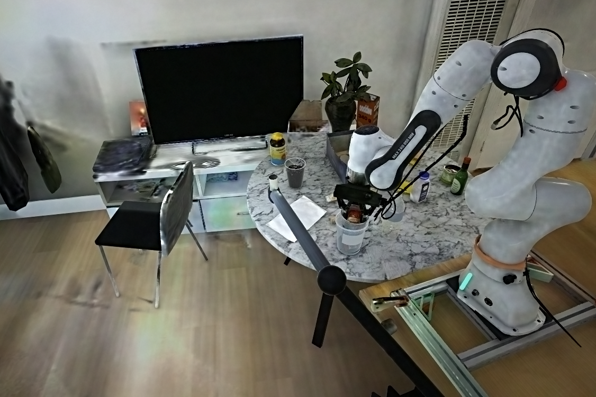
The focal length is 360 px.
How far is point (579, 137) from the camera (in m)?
0.736
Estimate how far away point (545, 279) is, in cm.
112.3
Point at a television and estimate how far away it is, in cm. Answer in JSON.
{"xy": [263, 70], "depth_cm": 208.0}
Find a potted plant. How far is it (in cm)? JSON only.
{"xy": [345, 107], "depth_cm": 208.2}
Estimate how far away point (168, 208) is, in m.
1.634
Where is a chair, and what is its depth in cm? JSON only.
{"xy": [148, 235], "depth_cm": 187.8}
